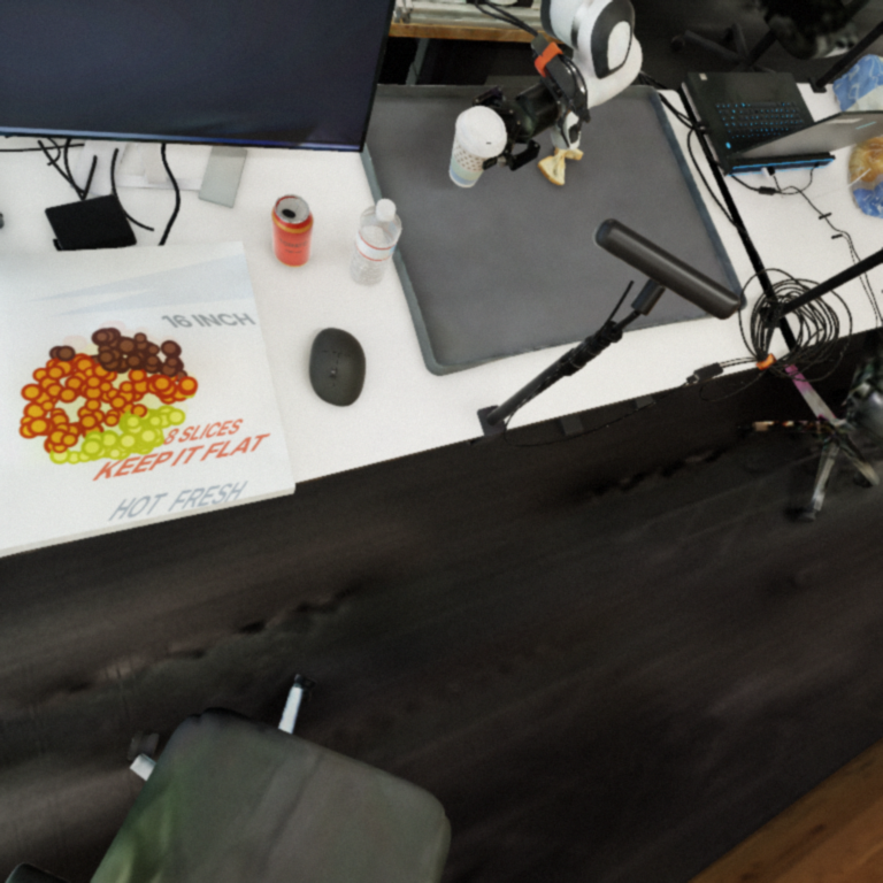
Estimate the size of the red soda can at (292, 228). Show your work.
Real size ≈ 12.5 cm
Edges: (292, 194), (292, 267)
Size in pixels = 267 − 194 = 73 px
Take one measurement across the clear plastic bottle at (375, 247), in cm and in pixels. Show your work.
Real size ≈ 6.9 cm
Edges: (354, 242), (392, 251)
Size in pixels = √((392 − 354)² + (251 − 242)²) = 39 px
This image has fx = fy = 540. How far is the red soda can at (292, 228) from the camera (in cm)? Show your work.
Depth = focal length × real size ÷ size in pixels = 540 × 12.5 ÷ 73 = 92.5 cm
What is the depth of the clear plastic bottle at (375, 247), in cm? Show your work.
Depth = focal length × real size ÷ size in pixels = 540 × 6.9 ÷ 39 = 95.5 cm
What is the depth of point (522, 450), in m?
1.86
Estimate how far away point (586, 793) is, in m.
1.64
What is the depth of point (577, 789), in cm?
163.3
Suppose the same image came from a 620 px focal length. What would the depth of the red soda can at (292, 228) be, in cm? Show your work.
Depth = focal length × real size ÷ size in pixels = 620 × 12.5 ÷ 73 = 106.2 cm
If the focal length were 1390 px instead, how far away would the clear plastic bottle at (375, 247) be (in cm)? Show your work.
Depth = focal length × real size ÷ size in pixels = 1390 × 6.9 ÷ 39 = 245.9 cm
